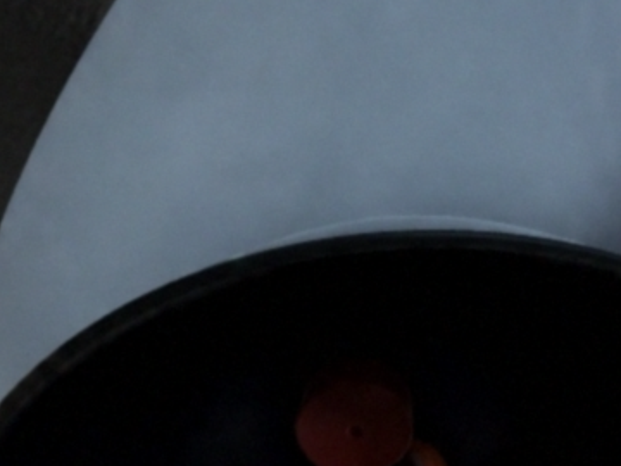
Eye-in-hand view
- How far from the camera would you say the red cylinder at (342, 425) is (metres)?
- Around 0.115 m.
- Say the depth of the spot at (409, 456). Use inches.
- Roughly 4.6 in.
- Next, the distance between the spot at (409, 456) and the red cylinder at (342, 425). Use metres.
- Estimated: 0.027 m.
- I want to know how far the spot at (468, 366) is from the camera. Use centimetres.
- 11.4 cm or so.
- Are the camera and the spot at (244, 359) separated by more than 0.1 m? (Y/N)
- Y.
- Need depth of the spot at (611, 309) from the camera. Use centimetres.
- 7.3 cm.
